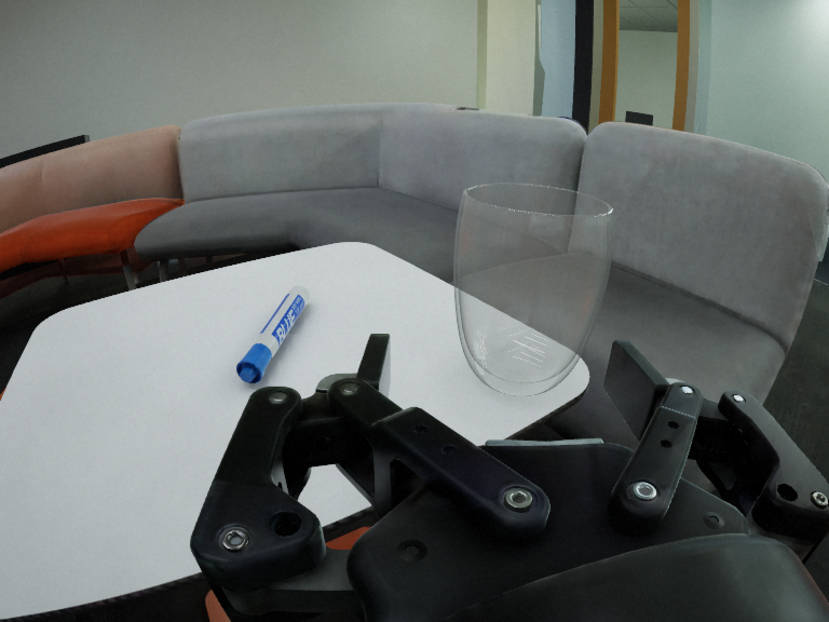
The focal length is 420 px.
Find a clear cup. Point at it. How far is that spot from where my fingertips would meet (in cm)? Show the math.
Where the fingertips would meet: pixel (498, 345), depth ≈ 16.9 cm
Clear cup: pixel (522, 279), depth ≈ 19.1 cm
Forward = object depth - fingertip depth = 19.1 - 16.9 = 2.2 cm
Right of the fingertips ≈ 1.6 cm
Down from the fingertips ≈ -2.9 cm
Straight-line distance = √(forward² + right² + down²) = √(2.2² + 1.6² + (-2.9)²) = 4.0 cm
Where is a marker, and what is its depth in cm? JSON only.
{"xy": [297, 300], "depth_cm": 32.9}
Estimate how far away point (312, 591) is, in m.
0.062
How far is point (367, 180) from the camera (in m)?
2.013
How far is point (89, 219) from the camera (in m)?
1.417
